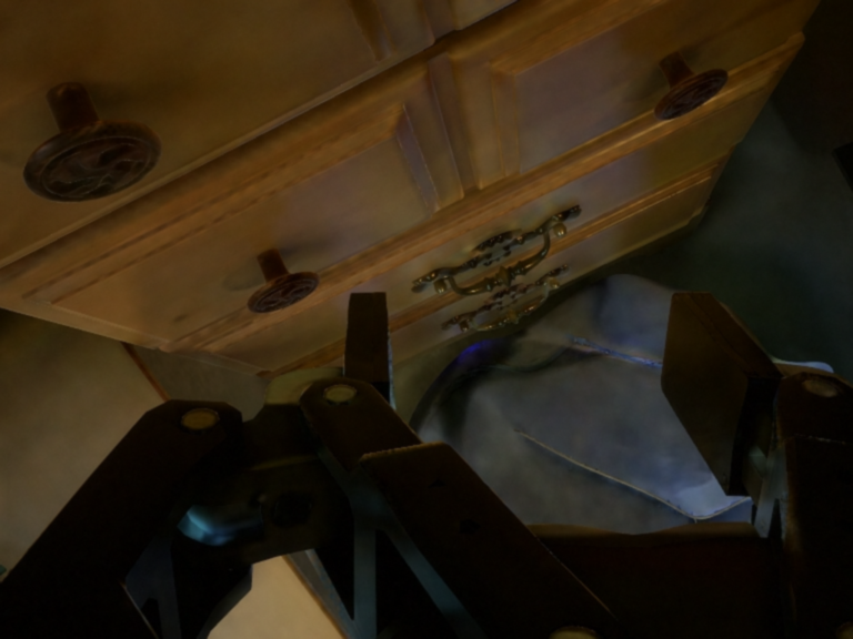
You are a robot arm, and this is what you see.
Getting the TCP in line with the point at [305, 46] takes 0.045 metres to the left and 0.044 metres up.
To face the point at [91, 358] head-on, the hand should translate 0.174 metres to the left and 0.130 metres down.
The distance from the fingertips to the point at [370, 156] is 0.166 metres.
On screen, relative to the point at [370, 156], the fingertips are lower.
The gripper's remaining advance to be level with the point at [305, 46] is 0.090 metres.
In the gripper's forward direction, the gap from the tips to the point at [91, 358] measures 0.263 metres.
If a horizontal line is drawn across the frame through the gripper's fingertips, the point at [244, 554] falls below it.
